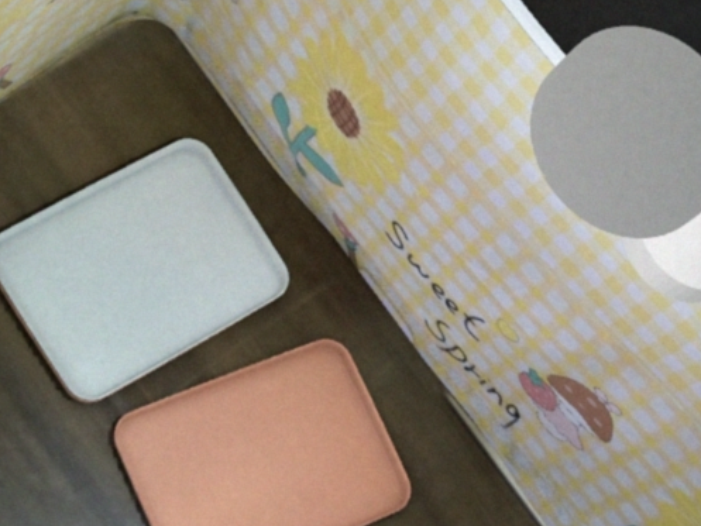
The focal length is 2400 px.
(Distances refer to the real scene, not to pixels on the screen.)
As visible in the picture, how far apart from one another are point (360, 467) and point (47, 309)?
0.40 m

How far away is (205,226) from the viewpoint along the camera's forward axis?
2.75 meters

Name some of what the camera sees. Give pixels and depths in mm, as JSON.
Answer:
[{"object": "orange tray", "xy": [325, 427], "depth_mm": 2725}, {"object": "white tray", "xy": [131, 248], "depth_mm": 2709}]

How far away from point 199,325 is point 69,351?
156 millimetres

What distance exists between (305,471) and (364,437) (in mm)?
85

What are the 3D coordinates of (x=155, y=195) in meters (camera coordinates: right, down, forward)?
(-0.222, -0.077, 2.742)

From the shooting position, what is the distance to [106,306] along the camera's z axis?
2.67m

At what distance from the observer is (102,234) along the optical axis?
2.70m

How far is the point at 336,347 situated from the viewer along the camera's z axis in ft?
9.04

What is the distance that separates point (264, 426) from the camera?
269.9 centimetres

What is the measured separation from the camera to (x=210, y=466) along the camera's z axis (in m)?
2.66

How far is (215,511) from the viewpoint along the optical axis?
2.64 m

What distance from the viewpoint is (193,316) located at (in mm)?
2707

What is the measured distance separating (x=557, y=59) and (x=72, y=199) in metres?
0.72

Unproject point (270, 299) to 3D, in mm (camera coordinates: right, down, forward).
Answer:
(-91, 42, 2730)
